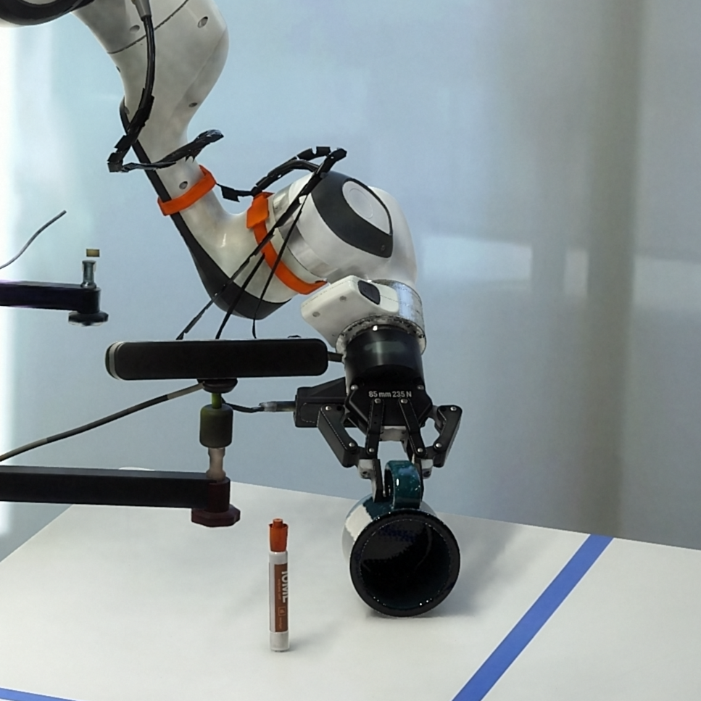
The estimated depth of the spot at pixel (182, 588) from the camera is 3.46 m.
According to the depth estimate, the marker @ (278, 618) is 3.30 m from the camera.
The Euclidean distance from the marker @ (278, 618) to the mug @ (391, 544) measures 0.20 m.
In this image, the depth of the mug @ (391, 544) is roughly 3.47 m.
